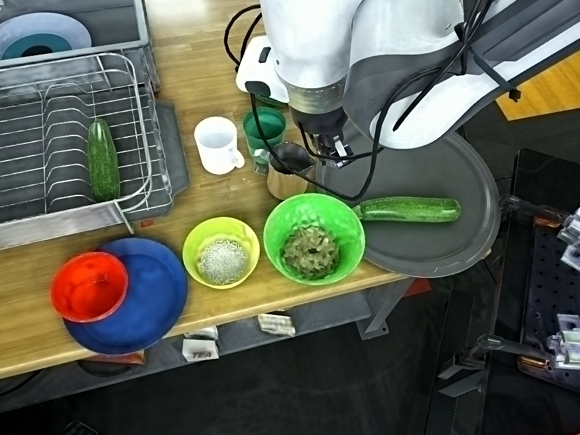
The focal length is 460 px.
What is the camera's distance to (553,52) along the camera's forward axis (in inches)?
11.85

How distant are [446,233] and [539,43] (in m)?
0.544

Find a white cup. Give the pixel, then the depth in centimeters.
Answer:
(225,151), 78.4 centimeters

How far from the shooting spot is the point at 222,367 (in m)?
1.414

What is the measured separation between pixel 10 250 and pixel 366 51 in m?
0.677

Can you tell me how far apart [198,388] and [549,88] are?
191.7cm

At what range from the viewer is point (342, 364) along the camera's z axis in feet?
4.699

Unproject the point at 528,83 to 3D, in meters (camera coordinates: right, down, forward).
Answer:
(1.073, -0.604, 2.058)

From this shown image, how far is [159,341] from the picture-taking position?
4.235ft

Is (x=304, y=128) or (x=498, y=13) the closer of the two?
(x=498, y=13)

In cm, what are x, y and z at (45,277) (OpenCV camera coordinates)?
(-39.0, 9.6, 73.8)

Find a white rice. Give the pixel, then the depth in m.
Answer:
(224, 260), 0.760 m

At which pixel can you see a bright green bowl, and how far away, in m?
(343,225), 0.764 m

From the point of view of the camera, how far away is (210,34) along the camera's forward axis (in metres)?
1.027

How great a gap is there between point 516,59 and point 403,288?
0.894m

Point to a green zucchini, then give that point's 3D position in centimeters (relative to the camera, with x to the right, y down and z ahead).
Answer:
(434, 211), at (24.5, -1.0, 78.1)

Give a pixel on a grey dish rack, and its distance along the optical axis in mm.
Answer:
(52,143), 825 mm

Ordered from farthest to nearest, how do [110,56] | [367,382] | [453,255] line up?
[367,382]
[110,56]
[453,255]

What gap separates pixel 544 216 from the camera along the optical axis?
79.3 cm

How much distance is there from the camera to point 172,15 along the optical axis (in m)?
1.051

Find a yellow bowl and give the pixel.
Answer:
[193,254]

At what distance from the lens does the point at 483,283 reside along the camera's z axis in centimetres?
158.2

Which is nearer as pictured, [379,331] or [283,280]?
[283,280]
